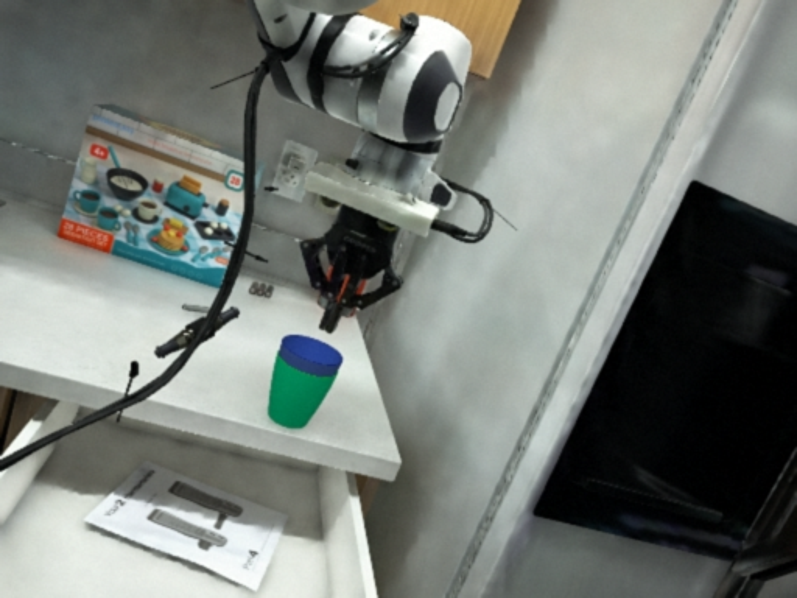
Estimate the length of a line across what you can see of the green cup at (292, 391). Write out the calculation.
True span ≈ 6.4 cm
Edges: (270, 383), (320, 403)
Span in pixels = √((320 − 270)² + (403 − 383)²) = 54 px
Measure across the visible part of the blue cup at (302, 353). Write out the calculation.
True span ≈ 7.4 cm
Edges: (280, 346), (340, 366)
Span in pixels = √((340 − 280)² + (366 − 346)²) = 63 px
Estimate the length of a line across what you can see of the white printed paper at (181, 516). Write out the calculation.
True span ≈ 21.0 cm
Edges: (115, 489), (272, 553)
Span in pixels = √((272 − 115)² + (553 − 489)²) = 170 px
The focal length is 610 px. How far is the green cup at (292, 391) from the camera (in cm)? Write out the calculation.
Depth = focal length × true span / span in pixels = 610 × 6.4 / 54 = 72.3 cm
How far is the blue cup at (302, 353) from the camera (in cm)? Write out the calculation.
Depth = focal length × true span / span in pixels = 610 × 7.4 / 63 = 71.7 cm
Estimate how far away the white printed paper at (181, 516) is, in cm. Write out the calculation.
Depth = focal length × true span / span in pixels = 610 × 21.0 / 170 = 75.4 cm
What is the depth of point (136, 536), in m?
0.691
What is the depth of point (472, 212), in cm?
101.3
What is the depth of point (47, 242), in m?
1.016
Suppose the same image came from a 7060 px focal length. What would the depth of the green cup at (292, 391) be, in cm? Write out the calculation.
Depth = focal length × true span / span in pixels = 7060 × 6.4 / 54 = 836.7 cm
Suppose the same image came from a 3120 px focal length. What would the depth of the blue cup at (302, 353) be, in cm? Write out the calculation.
Depth = focal length × true span / span in pixels = 3120 × 7.4 / 63 = 366.5 cm
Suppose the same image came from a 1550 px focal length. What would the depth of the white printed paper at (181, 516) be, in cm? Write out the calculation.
Depth = focal length × true span / span in pixels = 1550 × 21.0 / 170 = 191.5 cm
